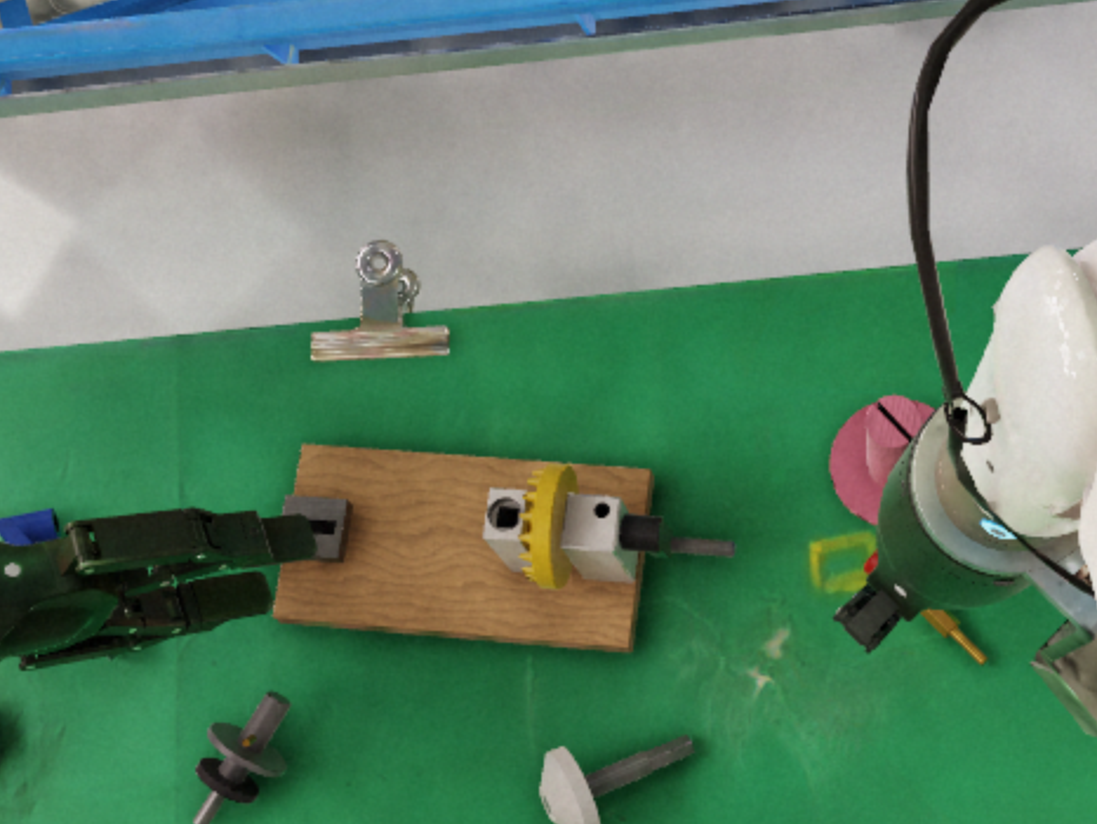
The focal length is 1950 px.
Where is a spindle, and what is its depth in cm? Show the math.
Position in the image: (224, 785)
Opposite edges: (219, 723), (258, 792)
Span in pixels = sqrt((258 - 219)^2 + (792 - 723)^2) = 79 px
True span ≈ 4.1 cm
Depth = focal length * true span / span in pixels = 1950 * 4.1 / 79 = 101.2 cm
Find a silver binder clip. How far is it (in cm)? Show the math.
Position in the image: (391, 304)
Opposite edges: (375, 240), (381, 357)
Span in pixels = sqrt((381 - 375)^2 + (357 - 240)^2) = 117 px
True span ≈ 6.5 cm
Depth = focal length * true span / span in pixels = 1950 * 6.5 / 117 = 108.3 cm
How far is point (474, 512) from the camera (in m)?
1.021
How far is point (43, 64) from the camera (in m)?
0.759
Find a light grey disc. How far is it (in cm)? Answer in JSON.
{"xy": [577, 794], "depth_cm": 94.3}
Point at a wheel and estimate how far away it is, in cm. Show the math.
Position in the image: (547, 573)
Opposite edges: (541, 588), (553, 464)
Span in pixels = sqrt((553 - 541)^2 + (588 - 464)^2) = 125 px
True span ≈ 6.1 cm
Depth = focal length * true span / span in pixels = 1950 * 6.1 / 125 = 95.2 cm
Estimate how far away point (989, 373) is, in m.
0.575
